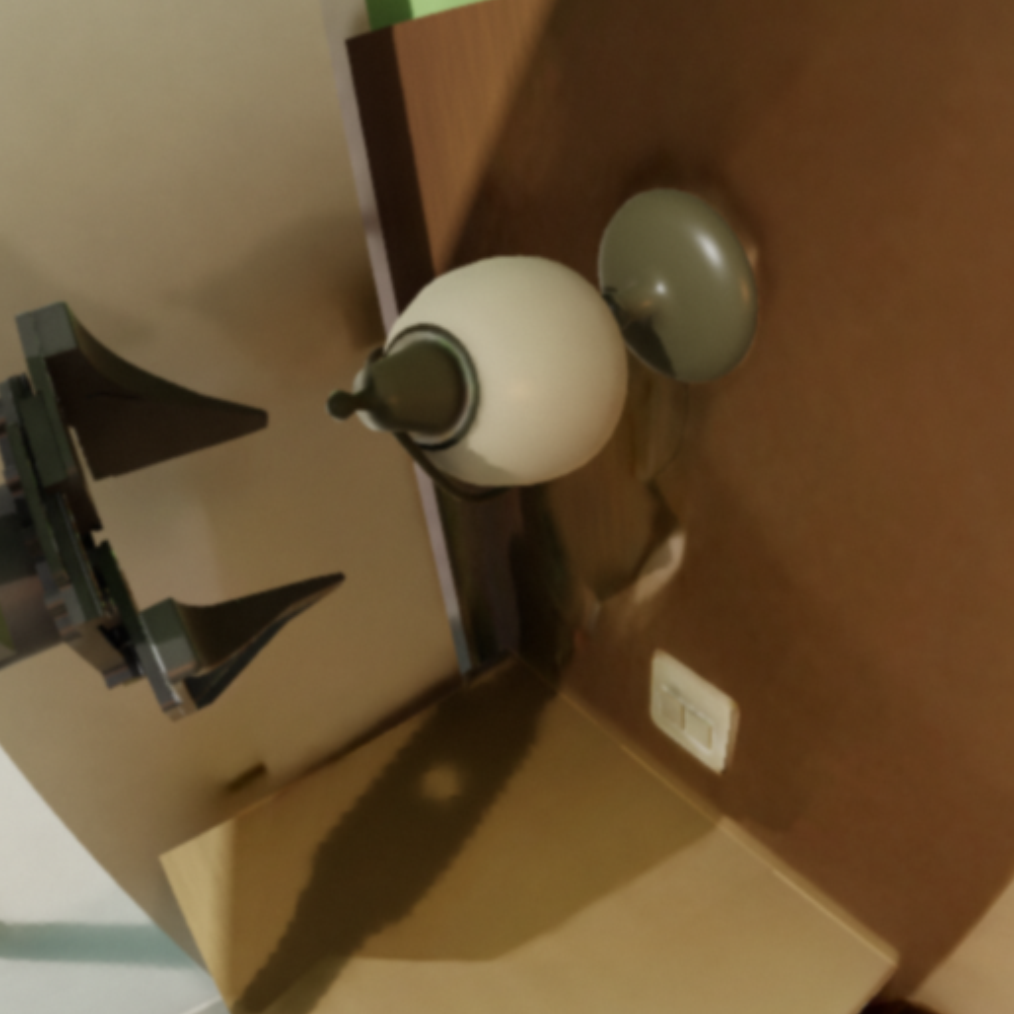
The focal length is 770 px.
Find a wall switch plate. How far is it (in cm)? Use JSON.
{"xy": [661, 669], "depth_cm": 55.2}
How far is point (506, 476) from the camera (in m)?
0.338
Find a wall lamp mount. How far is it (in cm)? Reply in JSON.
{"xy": [691, 290], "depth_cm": 35.6}
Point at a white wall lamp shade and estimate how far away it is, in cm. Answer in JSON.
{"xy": [525, 340], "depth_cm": 30.5}
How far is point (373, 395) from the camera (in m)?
0.286
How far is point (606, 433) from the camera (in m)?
0.349
